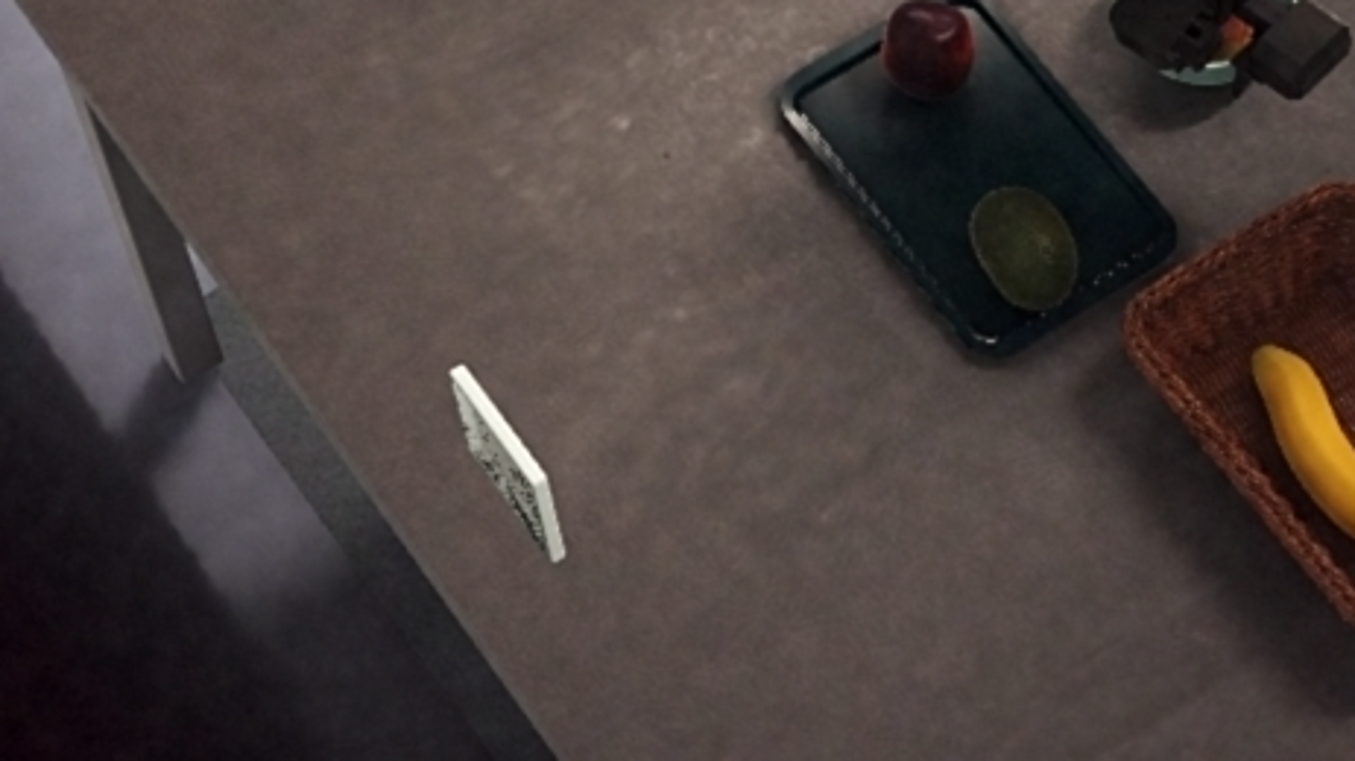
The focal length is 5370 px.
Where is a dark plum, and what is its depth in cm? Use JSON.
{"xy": [932, 30], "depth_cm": 357.0}
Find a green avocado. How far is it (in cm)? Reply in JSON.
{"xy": [1022, 250], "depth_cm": 347.5}
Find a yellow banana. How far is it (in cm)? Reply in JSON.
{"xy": [1324, 475], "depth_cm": 338.1}
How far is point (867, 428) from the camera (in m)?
3.484
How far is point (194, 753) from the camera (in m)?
4.248
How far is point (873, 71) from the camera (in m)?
3.631
